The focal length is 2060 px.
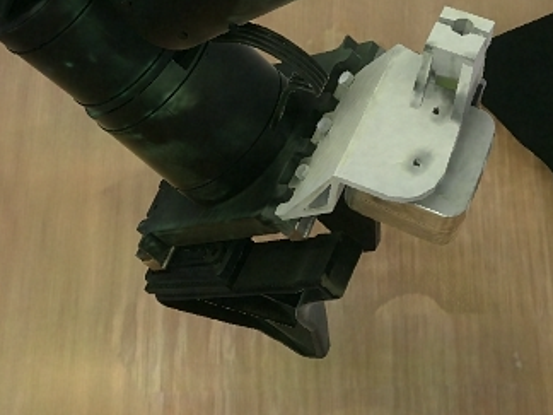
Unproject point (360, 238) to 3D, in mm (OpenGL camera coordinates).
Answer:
(35, -13, -848)

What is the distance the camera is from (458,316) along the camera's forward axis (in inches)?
37.06

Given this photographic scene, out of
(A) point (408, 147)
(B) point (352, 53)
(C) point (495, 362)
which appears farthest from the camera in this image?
(C) point (495, 362)

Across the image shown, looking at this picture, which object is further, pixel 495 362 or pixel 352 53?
pixel 495 362

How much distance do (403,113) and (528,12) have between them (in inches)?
14.42

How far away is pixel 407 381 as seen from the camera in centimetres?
92.4

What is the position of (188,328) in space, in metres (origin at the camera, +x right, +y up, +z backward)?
(-0.040, -0.055, -0.945)

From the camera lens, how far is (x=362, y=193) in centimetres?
68.7

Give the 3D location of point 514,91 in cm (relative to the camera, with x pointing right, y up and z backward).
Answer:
(11.3, 5.5, -97.5)

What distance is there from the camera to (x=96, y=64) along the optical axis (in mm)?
702

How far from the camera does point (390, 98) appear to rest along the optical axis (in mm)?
691

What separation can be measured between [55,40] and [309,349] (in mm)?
197

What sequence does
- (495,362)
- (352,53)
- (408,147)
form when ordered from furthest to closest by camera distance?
(495,362)
(352,53)
(408,147)

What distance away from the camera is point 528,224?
3.173ft

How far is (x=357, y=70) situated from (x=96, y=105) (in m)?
0.097

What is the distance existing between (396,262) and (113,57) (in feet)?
0.957

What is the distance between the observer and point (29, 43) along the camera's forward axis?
0.698 meters

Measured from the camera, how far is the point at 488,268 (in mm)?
955

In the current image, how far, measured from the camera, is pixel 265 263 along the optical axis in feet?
2.453

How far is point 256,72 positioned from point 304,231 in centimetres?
6.1
